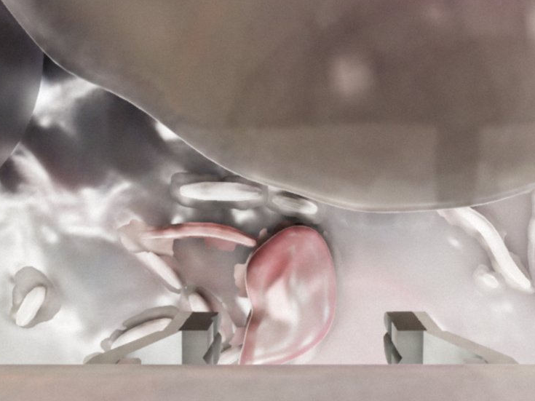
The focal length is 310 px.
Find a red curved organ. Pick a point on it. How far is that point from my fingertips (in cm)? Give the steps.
Where the fingertips would meet: pixel (302, 328), depth ~ 12.0 cm
Red curved organ: pixel (306, 275), depth ~ 15.3 cm
Forward = object depth - fingertip depth = 15.3 - 12.0 = 3.3 cm
Right of the fingertips ~ 0.1 cm
Down from the fingertips ~ -1.0 cm
Straight-line distance = sqrt(forward**2 + right**2 + down**2) = sqrt(3.3**2 + 0.1**2 + (-1.0)**2) = 3.4 cm
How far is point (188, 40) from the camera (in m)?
0.104
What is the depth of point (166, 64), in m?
0.104
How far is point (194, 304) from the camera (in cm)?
16.0
